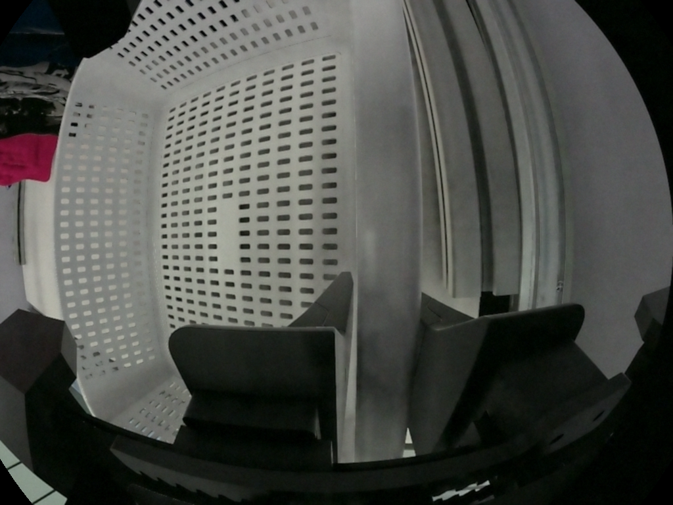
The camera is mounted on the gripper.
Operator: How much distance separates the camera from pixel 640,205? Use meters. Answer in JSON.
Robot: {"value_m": 0.094}
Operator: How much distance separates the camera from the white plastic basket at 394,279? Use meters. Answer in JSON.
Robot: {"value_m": 0.057}
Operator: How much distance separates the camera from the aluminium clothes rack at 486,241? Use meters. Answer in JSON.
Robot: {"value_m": 0.136}
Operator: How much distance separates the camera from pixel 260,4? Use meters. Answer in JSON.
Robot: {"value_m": 0.116}
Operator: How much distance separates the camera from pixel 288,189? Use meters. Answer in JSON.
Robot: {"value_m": 0.192}
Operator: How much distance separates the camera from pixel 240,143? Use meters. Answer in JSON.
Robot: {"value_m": 0.182}
